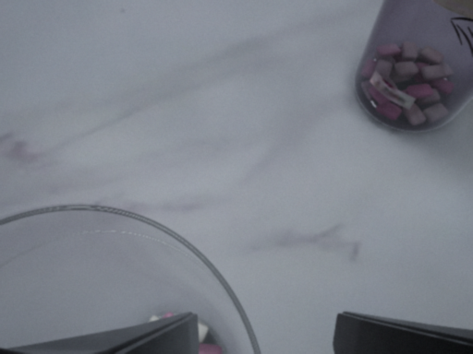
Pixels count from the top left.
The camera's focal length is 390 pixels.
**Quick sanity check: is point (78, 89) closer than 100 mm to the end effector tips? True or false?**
False.

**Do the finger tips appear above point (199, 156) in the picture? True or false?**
False.

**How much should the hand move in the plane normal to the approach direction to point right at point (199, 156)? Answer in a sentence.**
The gripper should go 33 mm left and 29 mm down.

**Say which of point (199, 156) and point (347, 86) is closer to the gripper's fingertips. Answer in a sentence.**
Closer one's point (199, 156).

